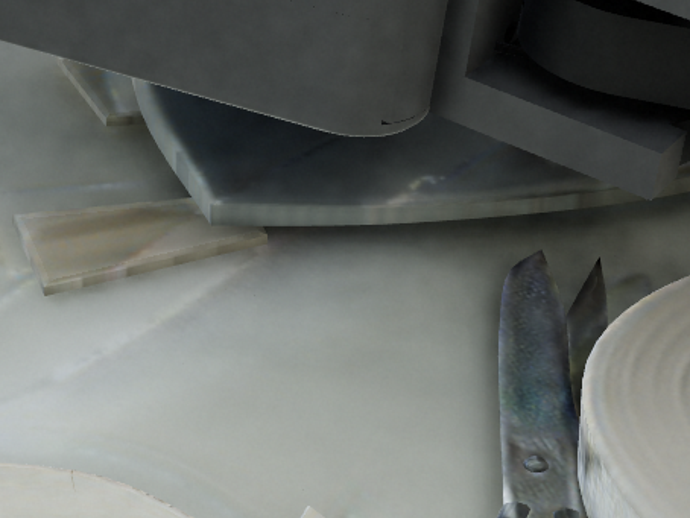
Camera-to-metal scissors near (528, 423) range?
About 422 mm from the camera.

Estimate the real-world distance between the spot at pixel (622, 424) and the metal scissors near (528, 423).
Estimated: 28 mm.

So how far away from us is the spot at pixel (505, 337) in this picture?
Around 441 mm.

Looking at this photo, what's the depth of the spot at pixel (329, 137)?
485 mm, roughly.

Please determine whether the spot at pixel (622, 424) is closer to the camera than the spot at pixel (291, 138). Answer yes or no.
Yes

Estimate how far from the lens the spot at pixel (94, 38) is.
Approximately 443 mm.

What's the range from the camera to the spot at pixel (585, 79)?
I'd estimate 431 mm.

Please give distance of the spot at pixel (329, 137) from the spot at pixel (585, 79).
About 68 mm, straight-line.

